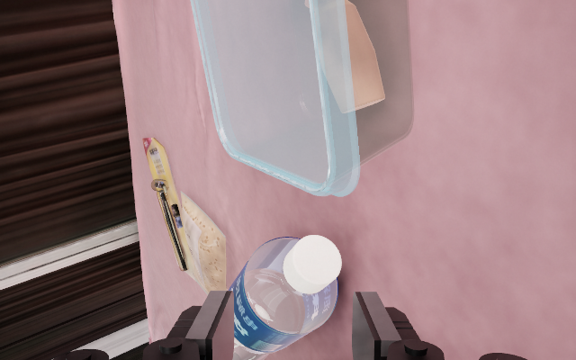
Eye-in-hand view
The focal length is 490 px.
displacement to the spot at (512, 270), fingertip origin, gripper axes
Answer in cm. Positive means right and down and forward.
[8.5, -0.4, 4.4]
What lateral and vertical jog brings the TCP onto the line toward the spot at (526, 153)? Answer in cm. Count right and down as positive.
[8.1, -5.1]
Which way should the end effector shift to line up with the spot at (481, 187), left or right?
right
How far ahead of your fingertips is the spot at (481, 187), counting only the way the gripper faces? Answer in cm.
4.9
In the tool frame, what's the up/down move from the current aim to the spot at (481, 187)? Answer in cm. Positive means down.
-3.6
